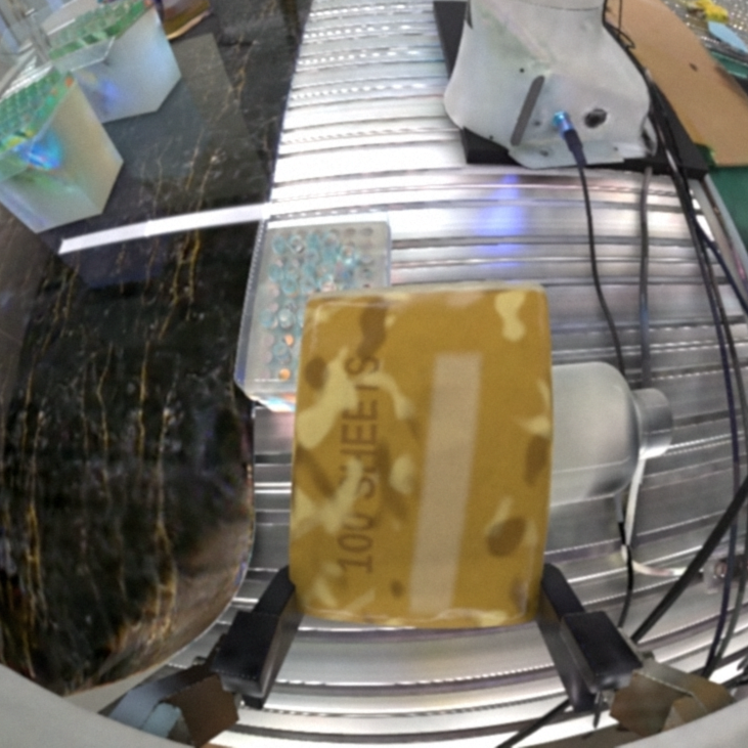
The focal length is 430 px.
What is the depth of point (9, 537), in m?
0.24
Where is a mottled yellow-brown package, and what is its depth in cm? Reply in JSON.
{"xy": [397, 400], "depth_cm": 13.5}
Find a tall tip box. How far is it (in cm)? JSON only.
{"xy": [82, 47], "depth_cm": 26.0}
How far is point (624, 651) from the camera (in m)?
0.08
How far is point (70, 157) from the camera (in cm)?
28.6
